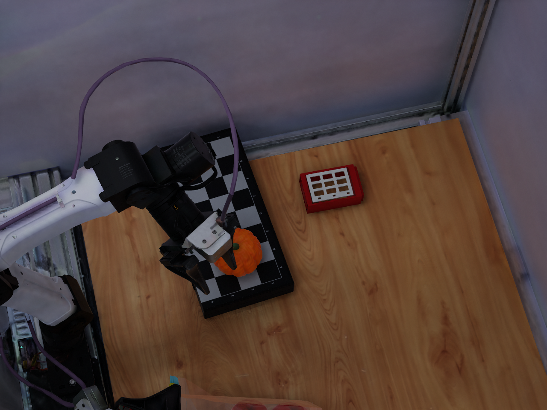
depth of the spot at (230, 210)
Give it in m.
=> 2.15 metres
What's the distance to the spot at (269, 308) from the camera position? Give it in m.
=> 2.11 metres
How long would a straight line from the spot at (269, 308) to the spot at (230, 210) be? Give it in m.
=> 0.18 metres
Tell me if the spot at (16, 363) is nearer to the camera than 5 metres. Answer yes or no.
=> yes
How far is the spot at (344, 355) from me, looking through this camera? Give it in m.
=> 2.08 metres
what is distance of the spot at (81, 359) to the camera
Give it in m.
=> 2.05 metres
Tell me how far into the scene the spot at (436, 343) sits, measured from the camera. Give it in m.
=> 2.09 metres
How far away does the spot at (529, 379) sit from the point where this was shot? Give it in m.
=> 2.07 metres
